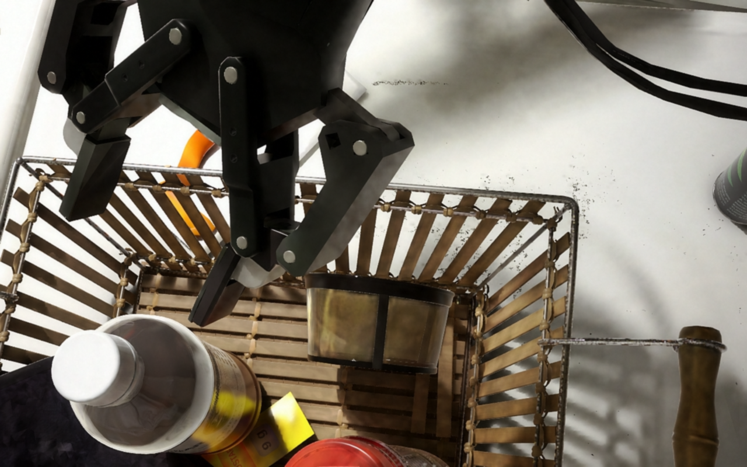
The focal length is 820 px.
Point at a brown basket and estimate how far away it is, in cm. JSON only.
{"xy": [257, 340], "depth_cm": 53.9}
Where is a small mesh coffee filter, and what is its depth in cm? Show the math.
Location: (397, 330)
Endpoints: (307, 315), (444, 331)
Size in the image = sqrt((444 - 307)^2 + (331 - 315)^2) = 138 px
True size ≈ 7.9 cm
Depth = focal length * true size / size in the image = 820 * 7.9 / 138 = 46.9 cm
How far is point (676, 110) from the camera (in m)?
0.559
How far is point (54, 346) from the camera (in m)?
0.555
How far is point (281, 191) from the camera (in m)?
0.294
